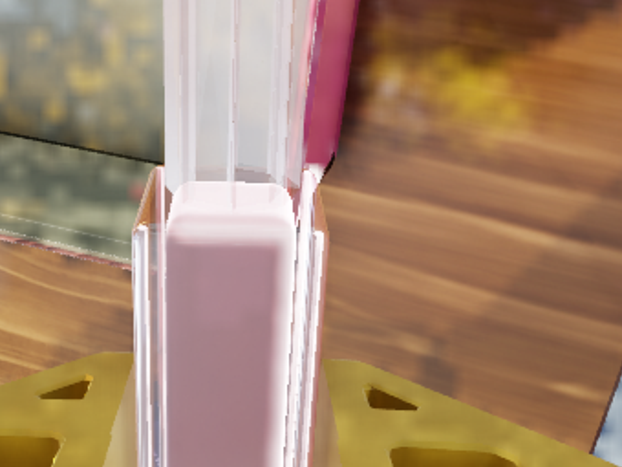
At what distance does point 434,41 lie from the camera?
19.2 centimetres

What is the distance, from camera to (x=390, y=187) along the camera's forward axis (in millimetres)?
209

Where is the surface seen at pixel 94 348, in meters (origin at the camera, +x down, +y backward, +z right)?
(0.036, -0.249, -0.069)

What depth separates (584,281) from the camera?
209 mm

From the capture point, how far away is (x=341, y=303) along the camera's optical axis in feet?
0.738

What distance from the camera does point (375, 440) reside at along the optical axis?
0.073m

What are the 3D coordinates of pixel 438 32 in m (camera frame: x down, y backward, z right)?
(-0.048, -0.191, 0.029)

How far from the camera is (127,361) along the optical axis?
86mm

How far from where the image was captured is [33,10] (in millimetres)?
206

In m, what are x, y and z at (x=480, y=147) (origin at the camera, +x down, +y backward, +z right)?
(-0.021, -0.200, 0.040)

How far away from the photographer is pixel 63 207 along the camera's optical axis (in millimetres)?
185

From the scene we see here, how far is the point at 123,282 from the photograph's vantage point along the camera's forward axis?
0.778ft
